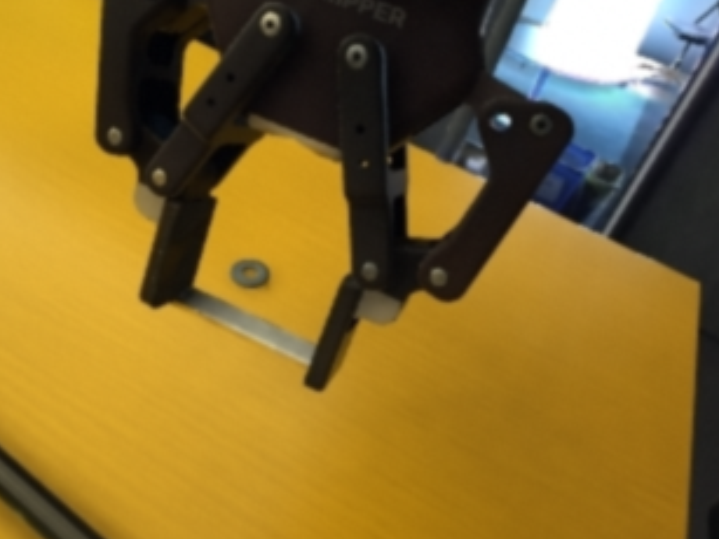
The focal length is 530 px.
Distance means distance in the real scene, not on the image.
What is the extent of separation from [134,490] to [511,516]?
0.140 meters

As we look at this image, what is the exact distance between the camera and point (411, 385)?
251 millimetres

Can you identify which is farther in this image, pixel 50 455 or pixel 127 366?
pixel 127 366

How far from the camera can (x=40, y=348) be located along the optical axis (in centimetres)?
22.6

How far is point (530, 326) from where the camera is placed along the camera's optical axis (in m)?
0.299

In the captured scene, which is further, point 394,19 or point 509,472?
point 509,472

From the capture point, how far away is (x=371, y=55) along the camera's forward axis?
0.132m

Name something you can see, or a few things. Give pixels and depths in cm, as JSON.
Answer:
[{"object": "metal strip", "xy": [226, 312], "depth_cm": 18.8}]

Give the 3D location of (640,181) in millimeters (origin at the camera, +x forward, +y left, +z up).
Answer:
(1803, -979, 307)

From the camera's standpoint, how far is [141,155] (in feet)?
0.550

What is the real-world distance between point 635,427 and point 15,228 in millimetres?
321

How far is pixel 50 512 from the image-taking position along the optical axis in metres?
0.173

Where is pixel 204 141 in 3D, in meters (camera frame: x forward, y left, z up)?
(0.153, 0.044, 0.037)

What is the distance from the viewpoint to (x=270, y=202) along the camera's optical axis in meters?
0.335

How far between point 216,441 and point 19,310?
107mm

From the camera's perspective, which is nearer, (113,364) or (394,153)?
(394,153)

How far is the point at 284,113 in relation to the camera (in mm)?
149

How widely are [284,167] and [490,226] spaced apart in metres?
0.254
